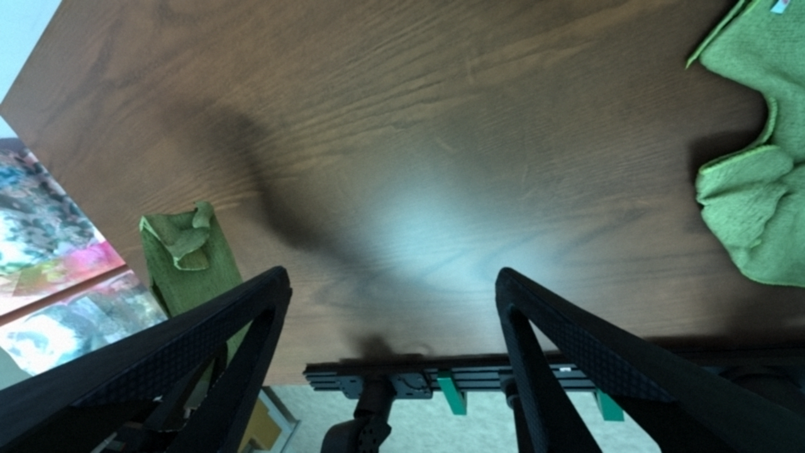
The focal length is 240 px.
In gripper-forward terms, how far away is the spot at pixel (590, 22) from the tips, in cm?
20.6 centimeters
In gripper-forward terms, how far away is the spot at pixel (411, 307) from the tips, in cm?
19.3 centimeters
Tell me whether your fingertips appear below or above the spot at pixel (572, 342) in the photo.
above
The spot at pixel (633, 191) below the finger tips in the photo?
no
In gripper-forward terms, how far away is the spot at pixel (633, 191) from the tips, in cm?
16.1 centimeters
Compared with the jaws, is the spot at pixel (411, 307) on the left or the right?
right
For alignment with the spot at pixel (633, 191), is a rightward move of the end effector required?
yes
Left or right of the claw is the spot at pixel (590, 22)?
right
